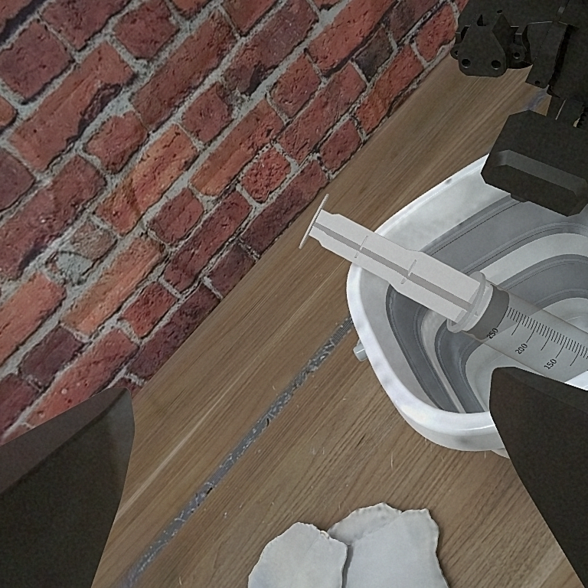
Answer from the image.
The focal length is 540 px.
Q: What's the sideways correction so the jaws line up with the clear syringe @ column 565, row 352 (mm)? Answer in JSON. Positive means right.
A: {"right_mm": 231}
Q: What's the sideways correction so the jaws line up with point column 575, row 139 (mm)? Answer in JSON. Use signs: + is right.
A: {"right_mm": 169}
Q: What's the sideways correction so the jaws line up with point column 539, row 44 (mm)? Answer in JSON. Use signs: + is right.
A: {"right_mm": 152}
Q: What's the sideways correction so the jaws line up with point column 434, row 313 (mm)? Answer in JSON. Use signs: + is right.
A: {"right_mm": 156}
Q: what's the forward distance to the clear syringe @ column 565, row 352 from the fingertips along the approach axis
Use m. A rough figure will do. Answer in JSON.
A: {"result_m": 0.29}
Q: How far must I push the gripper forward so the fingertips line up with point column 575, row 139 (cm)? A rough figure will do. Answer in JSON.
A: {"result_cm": 21}
